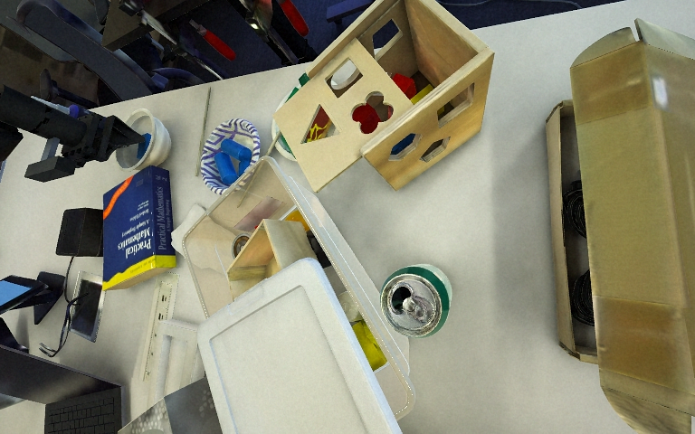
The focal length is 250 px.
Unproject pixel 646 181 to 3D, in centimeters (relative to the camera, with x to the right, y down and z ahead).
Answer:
(20.8, -2.5, 17.3)

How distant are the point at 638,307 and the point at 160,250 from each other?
68.3 centimetres

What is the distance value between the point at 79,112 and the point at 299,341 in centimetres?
71.8

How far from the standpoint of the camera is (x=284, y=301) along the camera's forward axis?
26.4 centimetres

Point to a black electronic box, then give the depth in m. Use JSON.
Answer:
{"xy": [75, 238], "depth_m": 0.593}

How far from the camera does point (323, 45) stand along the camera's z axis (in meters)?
1.45

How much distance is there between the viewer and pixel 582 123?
20.3 cm

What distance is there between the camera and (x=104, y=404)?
0.55 meters

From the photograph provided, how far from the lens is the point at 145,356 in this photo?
0.54 meters

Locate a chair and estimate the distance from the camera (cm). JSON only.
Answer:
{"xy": [132, 79], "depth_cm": 102.3}

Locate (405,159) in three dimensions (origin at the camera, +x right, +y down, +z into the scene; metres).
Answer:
(0.069, -0.067, 0.291)

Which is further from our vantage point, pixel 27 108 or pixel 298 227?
pixel 27 108

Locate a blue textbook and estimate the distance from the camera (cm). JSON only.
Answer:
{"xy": [145, 210], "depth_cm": 54.0}

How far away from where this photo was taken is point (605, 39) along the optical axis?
21.1cm

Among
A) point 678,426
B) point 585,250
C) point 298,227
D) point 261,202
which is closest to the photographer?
point 678,426

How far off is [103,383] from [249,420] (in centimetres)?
49.6

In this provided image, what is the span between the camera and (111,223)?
1.914 feet

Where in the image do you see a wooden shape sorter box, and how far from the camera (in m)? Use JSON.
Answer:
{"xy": [462, 87], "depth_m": 0.224}

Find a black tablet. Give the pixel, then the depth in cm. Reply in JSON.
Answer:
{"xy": [39, 294], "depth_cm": 71.2}

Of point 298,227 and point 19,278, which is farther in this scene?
point 19,278

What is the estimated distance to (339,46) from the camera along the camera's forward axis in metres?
0.28

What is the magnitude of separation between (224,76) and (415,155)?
0.53m
